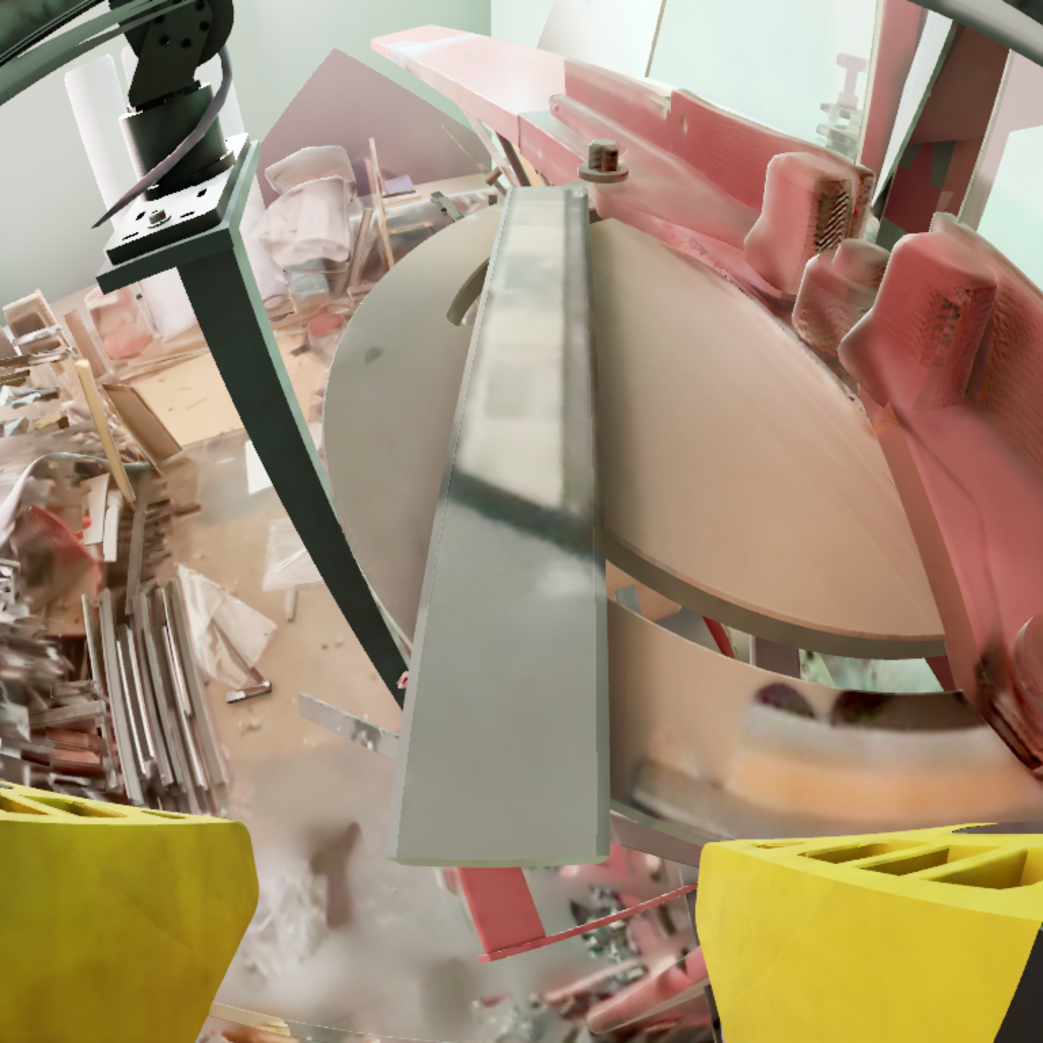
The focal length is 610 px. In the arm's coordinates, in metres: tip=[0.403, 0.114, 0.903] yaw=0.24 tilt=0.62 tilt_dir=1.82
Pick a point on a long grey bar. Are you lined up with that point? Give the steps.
Long grey bar: pixel (526, 617)
Going straight down, the gripper lands at: (551, 923)
Error right in the image: about 0.007 m (measured in the arm's xy plane; from this camera angle, the point appears left of the landing spot)
Error up in the image: about 0.049 m
Image right, in the arm's axes = (cos(yaw), sin(yaw)) = (cos(0.24), sin(0.24)) = (0.971, 0.238)
Image up, in the arm's axes = (-sin(yaw), cos(yaw)) = (-0.238, 0.971)
Move = error right * image right + error up * image up = 0.007 * (0.971, 0.238) + 0.049 * (-0.238, 0.971) = (-0.005, 0.049) m
New position = tip + move = (0.403, 0.114) + (-0.005, 0.049) = (0.398, 0.163) m
Length of the move = sqrt((-0.005)^2 + 0.049^2) = 0.049 m
Lined up (within 0.02 m)? 0.049 >= 0.02, so no
